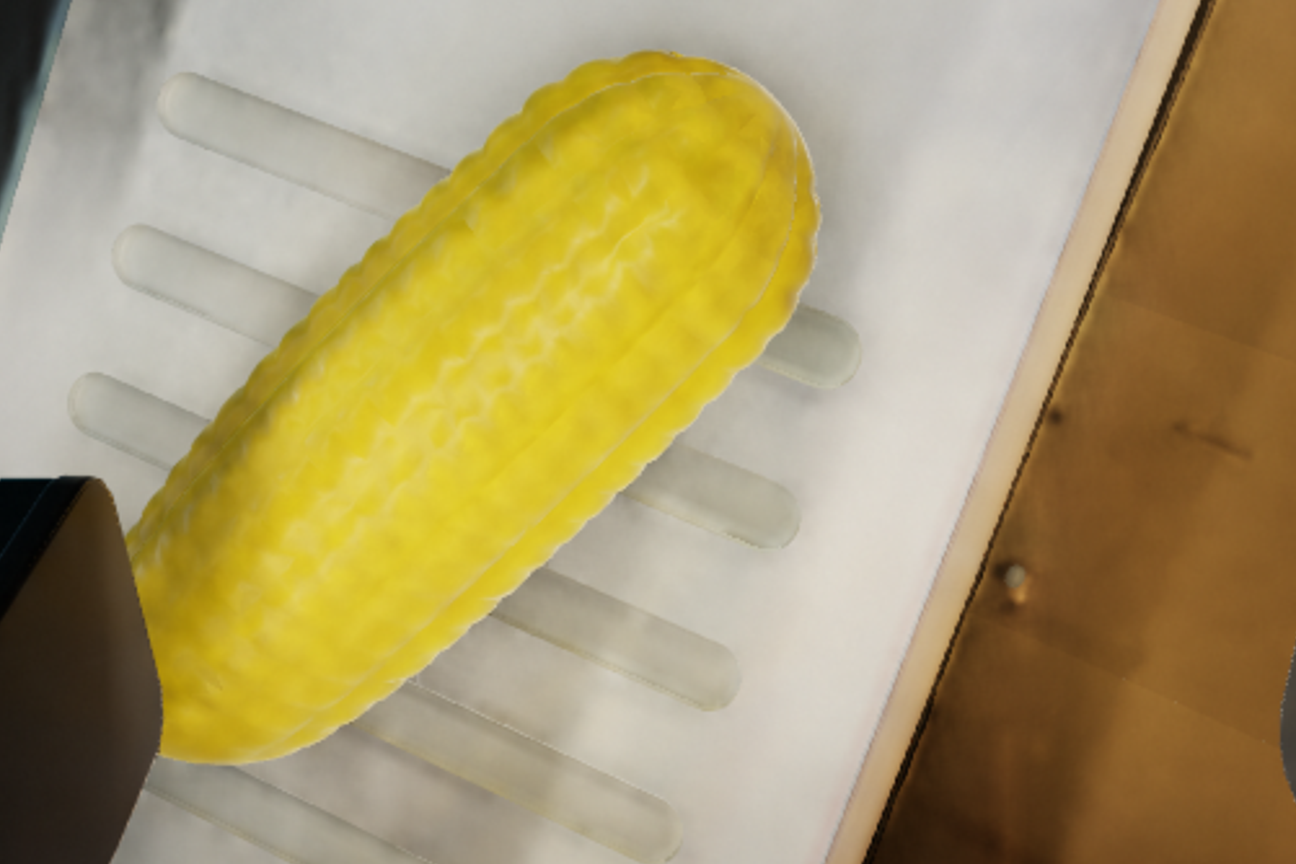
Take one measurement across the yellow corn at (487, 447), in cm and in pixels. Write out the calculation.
Real size ≈ 3.3 cm
Opposite edges: (332, 287), (574, 537)
Size in the image = √((574 - 332)² + (537 - 287)²) = 348 px
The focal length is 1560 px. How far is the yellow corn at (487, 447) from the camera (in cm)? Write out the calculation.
Depth = focal length × real size / size in the image = 1560 × 3.3 / 348 = 14.8 cm
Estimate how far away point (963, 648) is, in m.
0.261
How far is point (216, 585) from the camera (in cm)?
14.3
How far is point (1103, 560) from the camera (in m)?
0.255
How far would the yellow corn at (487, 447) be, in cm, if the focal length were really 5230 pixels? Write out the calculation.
Depth = focal length × real size / size in the image = 5230 × 3.3 / 348 = 49.6 cm
